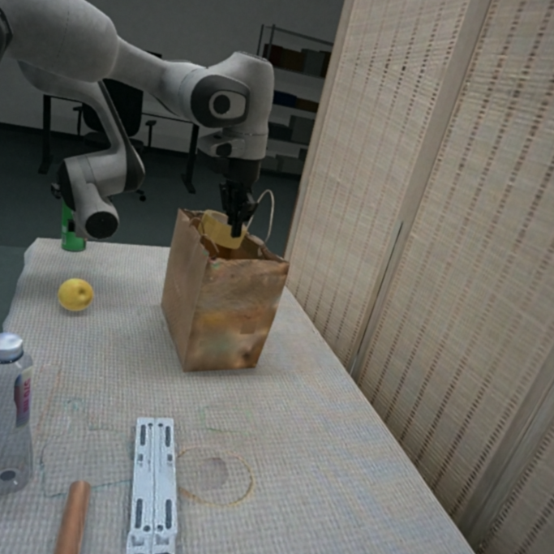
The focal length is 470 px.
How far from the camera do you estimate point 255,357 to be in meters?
1.025

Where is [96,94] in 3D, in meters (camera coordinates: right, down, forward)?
(-0.365, -0.369, 0.961)

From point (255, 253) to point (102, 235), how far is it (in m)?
0.338

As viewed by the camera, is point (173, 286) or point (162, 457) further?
point (173, 286)

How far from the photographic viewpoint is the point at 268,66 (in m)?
0.844

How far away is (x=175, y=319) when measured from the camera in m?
1.046

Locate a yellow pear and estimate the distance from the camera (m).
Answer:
(78, 299), 1.053 m

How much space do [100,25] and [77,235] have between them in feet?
1.998

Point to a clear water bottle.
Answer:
(8, 411)

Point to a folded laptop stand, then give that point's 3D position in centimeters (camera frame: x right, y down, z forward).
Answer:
(158,469), at (-18.2, 29.4, 71.4)

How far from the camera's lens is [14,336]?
22.99 inches

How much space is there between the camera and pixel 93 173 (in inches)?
39.58

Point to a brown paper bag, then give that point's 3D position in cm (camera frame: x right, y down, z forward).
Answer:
(238, 283), at (-7.5, 1.3, 92.1)

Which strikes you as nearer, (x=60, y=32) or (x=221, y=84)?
(x=60, y=32)

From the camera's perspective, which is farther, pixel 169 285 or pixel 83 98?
pixel 169 285

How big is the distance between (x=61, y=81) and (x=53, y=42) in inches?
12.39

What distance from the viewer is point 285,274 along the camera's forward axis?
0.960 metres

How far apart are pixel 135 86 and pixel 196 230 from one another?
306 millimetres

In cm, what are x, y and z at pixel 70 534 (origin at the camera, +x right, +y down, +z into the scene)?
(-25.6, 32.0, 57.7)

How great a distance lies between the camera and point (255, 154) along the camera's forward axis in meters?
0.904

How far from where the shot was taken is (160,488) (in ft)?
2.240
